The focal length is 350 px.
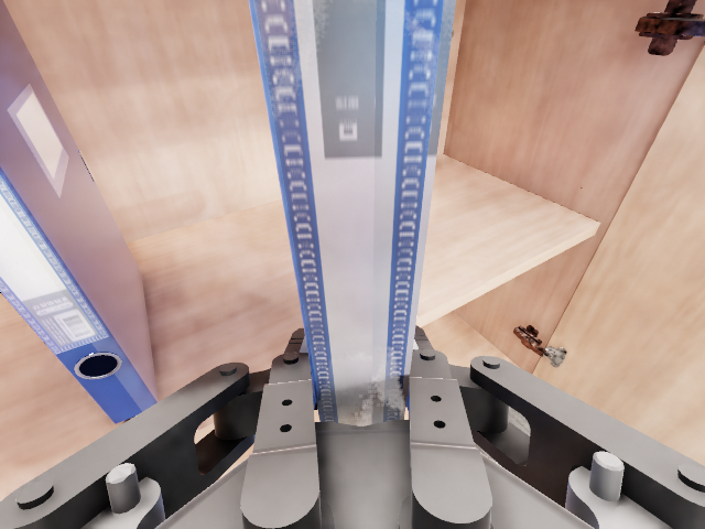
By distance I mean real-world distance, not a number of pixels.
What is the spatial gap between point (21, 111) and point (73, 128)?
24.9 cm

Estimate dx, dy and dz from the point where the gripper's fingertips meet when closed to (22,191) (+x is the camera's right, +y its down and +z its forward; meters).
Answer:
(-0.199, -0.077, 0.057)

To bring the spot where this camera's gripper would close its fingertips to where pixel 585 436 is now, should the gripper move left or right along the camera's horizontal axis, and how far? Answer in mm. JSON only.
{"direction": "right", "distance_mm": 47}

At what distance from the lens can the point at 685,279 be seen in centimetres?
53.2

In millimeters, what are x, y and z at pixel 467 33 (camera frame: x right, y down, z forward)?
(225, -450, 682)

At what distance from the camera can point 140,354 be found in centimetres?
33.9

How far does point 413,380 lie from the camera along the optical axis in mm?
89

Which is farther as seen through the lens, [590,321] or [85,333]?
[590,321]

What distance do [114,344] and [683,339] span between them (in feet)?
2.586

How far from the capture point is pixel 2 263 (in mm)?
214

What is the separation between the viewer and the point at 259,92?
55.3 cm

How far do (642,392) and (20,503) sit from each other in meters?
0.872

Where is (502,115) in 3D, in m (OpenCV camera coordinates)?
(0.291, -0.289, 0.676)

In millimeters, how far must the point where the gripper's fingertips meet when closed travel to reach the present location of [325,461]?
80

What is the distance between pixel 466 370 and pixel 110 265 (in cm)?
36.6

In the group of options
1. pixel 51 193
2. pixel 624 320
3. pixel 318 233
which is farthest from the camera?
pixel 624 320

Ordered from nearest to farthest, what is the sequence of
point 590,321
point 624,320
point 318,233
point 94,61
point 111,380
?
1. point 318,233
2. point 111,380
3. point 94,61
4. point 624,320
5. point 590,321

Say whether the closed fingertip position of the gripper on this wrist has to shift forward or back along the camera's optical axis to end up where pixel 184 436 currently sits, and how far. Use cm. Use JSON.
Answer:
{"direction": "back", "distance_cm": 6.6}

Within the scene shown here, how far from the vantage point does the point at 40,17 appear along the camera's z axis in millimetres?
392

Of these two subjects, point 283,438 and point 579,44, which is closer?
point 283,438

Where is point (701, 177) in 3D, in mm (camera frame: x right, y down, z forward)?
(470, -117, 471)

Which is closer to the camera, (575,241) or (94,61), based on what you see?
(94,61)

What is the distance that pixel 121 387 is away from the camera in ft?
1.002

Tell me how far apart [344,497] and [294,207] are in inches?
2.07

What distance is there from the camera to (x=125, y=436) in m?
0.079

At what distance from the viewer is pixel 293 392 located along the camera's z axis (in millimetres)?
85

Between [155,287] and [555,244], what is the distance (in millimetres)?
591
